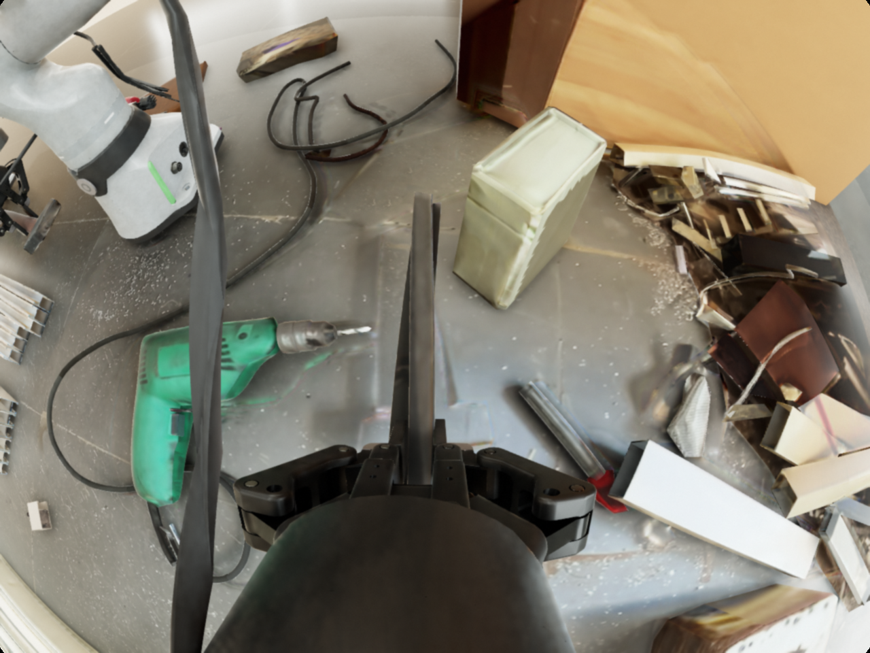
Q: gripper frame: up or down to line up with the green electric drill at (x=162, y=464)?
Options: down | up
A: down
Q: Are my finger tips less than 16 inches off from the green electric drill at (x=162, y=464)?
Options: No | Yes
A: Yes
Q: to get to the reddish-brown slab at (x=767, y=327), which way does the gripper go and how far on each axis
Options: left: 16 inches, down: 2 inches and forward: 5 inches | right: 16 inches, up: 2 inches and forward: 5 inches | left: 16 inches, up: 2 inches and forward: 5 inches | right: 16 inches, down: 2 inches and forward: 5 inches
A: right: 16 inches, up: 2 inches and forward: 5 inches
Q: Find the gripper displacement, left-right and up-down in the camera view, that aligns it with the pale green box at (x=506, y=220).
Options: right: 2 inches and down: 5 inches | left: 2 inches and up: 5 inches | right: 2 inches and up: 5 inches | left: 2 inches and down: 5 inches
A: right: 2 inches and up: 5 inches
